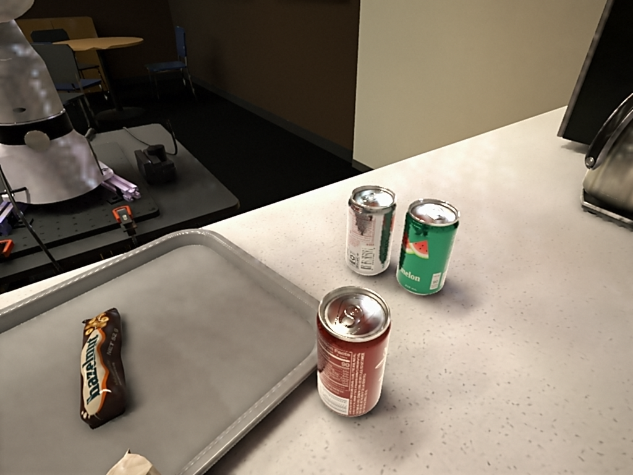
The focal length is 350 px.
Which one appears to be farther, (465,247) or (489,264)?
(465,247)

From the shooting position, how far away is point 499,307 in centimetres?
40.7

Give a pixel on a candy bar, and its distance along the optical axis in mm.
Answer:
[95, 370], 315 mm

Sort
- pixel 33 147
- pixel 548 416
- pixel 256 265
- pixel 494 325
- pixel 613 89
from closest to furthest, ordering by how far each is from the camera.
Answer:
pixel 548 416 < pixel 494 325 < pixel 256 265 < pixel 33 147 < pixel 613 89

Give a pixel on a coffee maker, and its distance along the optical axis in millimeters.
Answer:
(590,203), 574 millimeters

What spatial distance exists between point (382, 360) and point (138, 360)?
0.795ft

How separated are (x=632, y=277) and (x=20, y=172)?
945mm

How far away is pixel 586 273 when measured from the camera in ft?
1.486

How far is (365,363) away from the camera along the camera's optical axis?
0.260m

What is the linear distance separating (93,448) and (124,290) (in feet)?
0.623

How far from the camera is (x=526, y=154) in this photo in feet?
2.526

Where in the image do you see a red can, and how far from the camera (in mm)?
(366, 316), 265 mm

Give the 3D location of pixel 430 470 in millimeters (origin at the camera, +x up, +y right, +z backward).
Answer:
(-179, 88, -271)

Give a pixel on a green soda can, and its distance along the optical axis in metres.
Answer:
(431, 217), 0.374 metres

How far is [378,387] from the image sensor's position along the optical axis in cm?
29.4

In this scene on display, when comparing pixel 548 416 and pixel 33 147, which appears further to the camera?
pixel 33 147

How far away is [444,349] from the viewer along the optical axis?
1.183 ft

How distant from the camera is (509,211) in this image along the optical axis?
57.9 cm

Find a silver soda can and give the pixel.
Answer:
[369,255]

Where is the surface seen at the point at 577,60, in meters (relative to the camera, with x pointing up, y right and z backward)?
(0.692, 1.024, -1.382)

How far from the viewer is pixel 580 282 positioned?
0.438 meters

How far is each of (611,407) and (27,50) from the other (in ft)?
2.958
